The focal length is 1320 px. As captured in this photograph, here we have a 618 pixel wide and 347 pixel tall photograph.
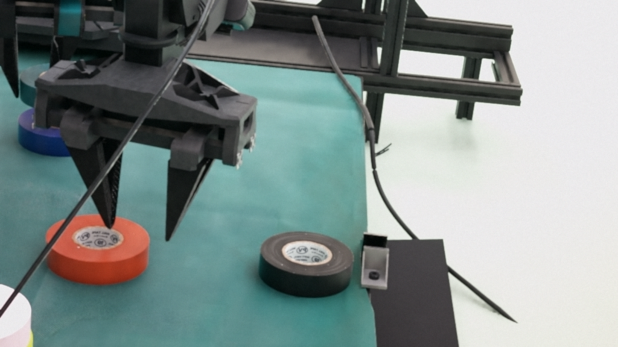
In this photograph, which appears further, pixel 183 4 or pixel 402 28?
pixel 402 28

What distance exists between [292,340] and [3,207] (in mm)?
281

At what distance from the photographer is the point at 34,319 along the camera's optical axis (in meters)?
0.892

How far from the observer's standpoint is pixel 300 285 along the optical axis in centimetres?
95.2

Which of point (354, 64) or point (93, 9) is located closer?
point (93, 9)

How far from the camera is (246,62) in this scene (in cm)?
140.4

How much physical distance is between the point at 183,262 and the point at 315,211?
148 millimetres

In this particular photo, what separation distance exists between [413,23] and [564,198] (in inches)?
11.06

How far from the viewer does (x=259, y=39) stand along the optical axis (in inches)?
58.64

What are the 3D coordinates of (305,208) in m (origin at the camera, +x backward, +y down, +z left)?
(-1.093, 0.029, 0.003)

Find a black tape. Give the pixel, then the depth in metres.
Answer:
(324, 261), 0.970 metres

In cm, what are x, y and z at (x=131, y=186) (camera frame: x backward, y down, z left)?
(-109.7, 1.1, 14.8)

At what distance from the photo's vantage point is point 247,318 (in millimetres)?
922

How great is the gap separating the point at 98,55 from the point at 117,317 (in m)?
0.527

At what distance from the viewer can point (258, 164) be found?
3.818ft

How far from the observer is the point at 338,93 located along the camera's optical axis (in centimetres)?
134.8

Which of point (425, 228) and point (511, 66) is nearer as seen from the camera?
point (425, 228)

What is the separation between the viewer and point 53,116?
0.921 meters

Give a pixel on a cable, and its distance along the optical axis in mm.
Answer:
(372, 140), 1236 mm
